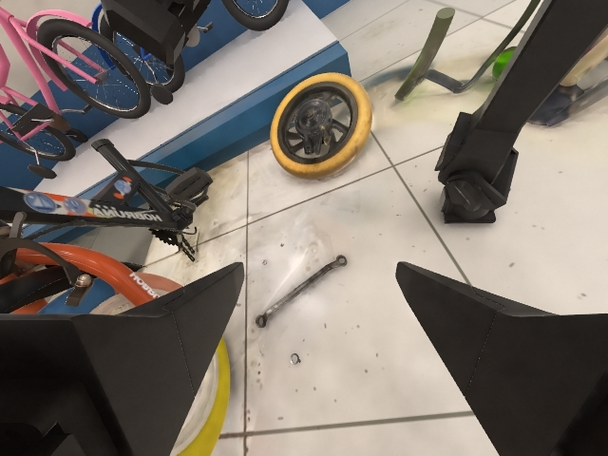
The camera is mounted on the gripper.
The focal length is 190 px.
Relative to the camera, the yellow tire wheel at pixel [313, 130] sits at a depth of 45.2 centimetres.
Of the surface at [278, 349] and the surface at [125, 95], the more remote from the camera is the surface at [125, 95].
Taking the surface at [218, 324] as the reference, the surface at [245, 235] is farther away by 42.1 centimetres.
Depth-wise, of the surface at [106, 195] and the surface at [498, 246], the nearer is the surface at [498, 246].
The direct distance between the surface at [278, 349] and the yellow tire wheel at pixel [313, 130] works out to 46.4 centimetres.
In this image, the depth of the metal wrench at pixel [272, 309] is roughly 35.8 centimetres.
